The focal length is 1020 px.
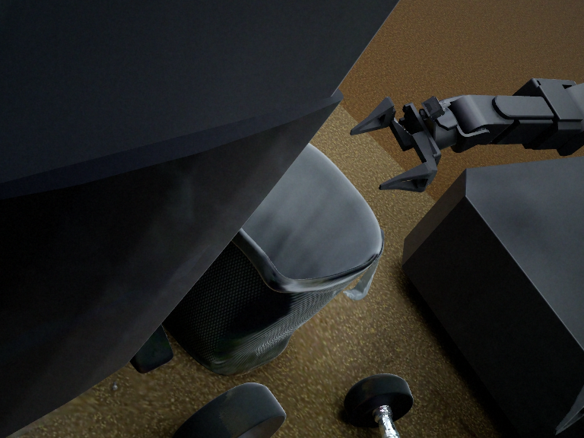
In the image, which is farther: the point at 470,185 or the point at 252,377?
the point at 470,185

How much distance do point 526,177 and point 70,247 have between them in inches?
47.88

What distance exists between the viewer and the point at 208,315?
1.520m

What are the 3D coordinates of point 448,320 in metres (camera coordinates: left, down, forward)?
(-0.289, 0.188, 1.876)

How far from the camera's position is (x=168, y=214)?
1.080 m

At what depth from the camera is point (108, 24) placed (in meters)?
0.764

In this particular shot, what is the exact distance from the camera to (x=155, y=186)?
3.268 ft

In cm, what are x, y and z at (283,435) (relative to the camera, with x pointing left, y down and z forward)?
(1.4, 33.6, 157.6)

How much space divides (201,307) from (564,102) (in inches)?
28.55

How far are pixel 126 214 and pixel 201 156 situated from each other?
0.094m

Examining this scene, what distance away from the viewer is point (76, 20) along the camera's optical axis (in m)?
0.731

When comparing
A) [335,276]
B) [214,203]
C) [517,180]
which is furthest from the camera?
[517,180]

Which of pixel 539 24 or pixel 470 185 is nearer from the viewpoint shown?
pixel 470 185

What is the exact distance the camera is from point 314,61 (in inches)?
42.80

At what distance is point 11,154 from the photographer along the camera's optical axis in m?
0.814

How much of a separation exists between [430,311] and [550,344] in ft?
1.009

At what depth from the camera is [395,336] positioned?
1.873m

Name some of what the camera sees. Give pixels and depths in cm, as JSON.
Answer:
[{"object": "small black dumbbell", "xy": [372, 395], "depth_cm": 160.7}]
